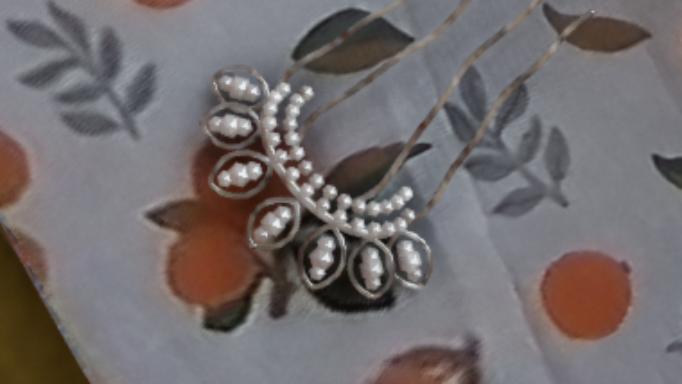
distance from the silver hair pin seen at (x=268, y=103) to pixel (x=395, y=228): 0.042 meters
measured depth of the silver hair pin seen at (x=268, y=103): 0.249 meters
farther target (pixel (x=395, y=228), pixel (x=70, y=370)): Pixel (x=70, y=370)
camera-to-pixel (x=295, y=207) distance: 0.251 meters
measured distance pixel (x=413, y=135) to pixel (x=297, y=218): 0.033 meters
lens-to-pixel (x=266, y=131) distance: 0.250 meters
